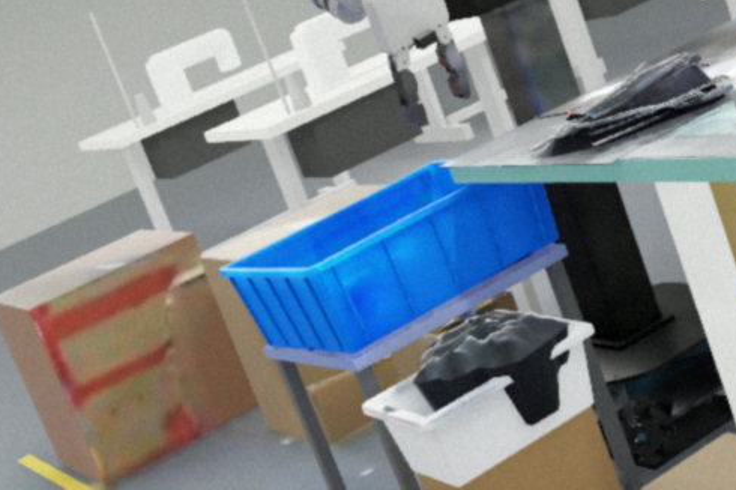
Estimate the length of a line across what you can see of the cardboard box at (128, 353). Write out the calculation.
Real size: about 73.0 cm
Edge pixels: (84, 255), (172, 450)
Size in the image = sqrt((172 - 84)^2 + (450 - 255)^2) = 214 px
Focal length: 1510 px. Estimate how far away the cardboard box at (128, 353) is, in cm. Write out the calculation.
Depth = focal length * real size / size in the image = 1510 * 73.0 / 214 = 515.1 cm
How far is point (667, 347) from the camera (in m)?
3.394
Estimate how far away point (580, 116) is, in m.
2.679
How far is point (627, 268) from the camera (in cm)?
349.9
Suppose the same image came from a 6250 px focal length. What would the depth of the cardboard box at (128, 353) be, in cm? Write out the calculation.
Depth = focal length * real size / size in the image = 6250 * 73.0 / 214 = 2132.0 cm
